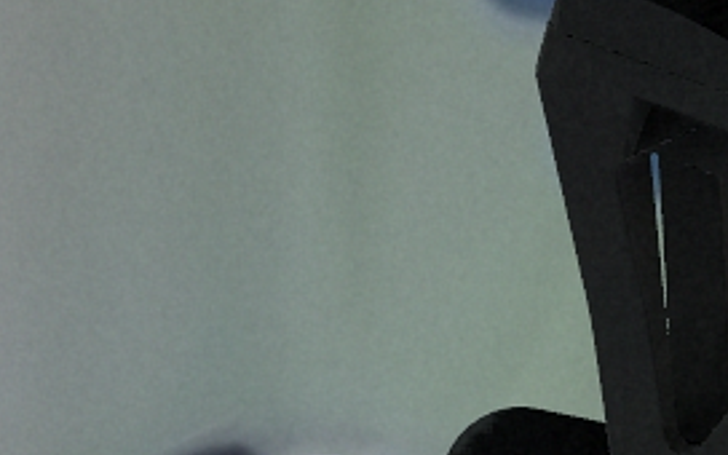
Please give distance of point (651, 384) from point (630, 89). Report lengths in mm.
50 mm
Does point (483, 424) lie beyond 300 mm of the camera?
Yes
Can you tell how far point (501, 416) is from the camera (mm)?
586 mm
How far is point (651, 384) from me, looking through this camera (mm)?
548 mm
